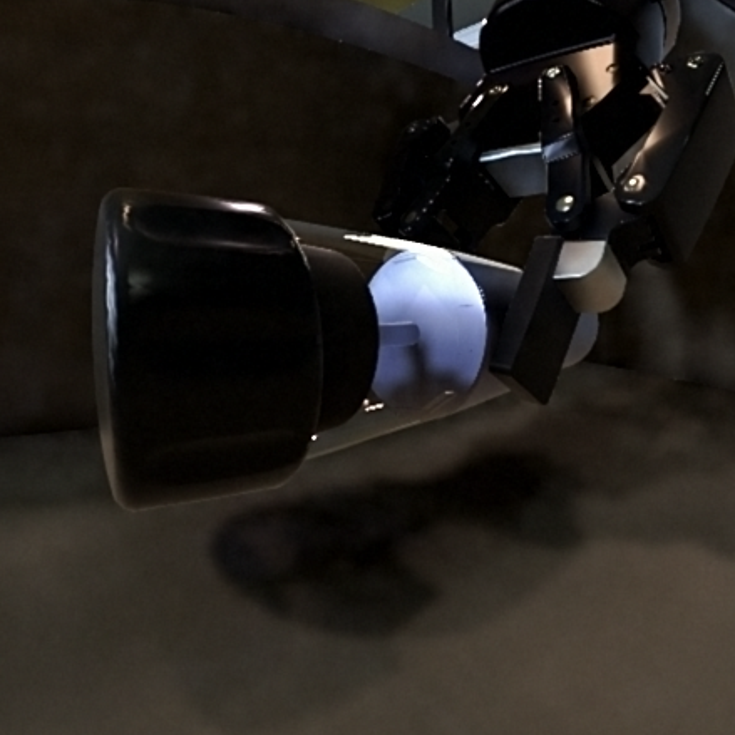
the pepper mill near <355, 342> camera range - 3.1 inches
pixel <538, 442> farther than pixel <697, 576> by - 3.3 inches
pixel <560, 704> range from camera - 2.2 inches
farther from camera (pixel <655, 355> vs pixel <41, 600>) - pixel <655, 355>
